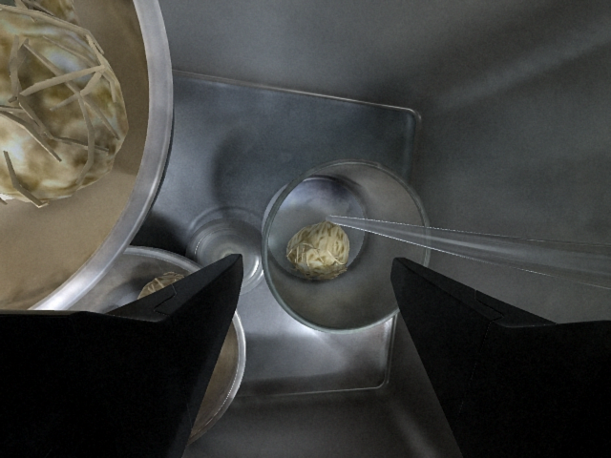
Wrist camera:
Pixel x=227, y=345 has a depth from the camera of 34.9 cm.
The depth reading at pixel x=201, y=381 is 7.7 cm.
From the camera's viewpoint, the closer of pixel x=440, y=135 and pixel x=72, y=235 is pixel x=72, y=235.
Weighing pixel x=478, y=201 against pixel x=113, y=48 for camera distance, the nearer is pixel x=113, y=48.
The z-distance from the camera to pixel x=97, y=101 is 11.0 cm.
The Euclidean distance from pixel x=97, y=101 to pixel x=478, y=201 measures 32.4 cm.
